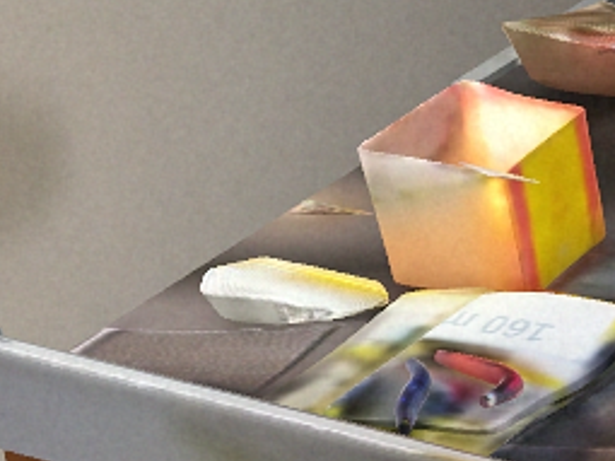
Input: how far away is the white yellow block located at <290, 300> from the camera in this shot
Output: 8.6 ft
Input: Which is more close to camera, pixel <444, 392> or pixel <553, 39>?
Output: Pixel <444, 392>
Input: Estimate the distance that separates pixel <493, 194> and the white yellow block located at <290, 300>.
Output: 0.5 ft
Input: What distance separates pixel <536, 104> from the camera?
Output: 8.7 ft
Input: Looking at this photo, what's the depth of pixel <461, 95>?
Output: 8.8 ft
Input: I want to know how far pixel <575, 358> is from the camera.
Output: 8.2 ft
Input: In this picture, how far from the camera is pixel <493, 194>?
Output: 8.4 ft
